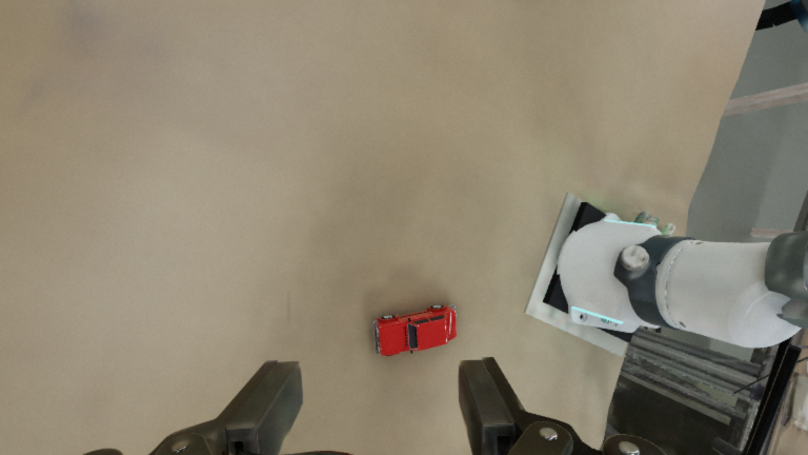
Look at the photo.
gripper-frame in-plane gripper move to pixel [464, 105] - Right 0.09 m and up 0.21 m.
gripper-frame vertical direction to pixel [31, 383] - Down.
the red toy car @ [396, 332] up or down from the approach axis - Down.
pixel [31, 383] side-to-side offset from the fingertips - Left 0.34 m.
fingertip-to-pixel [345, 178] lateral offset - Left 0.06 m.
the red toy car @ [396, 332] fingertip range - 0.28 m.
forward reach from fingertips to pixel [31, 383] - 0.16 m.
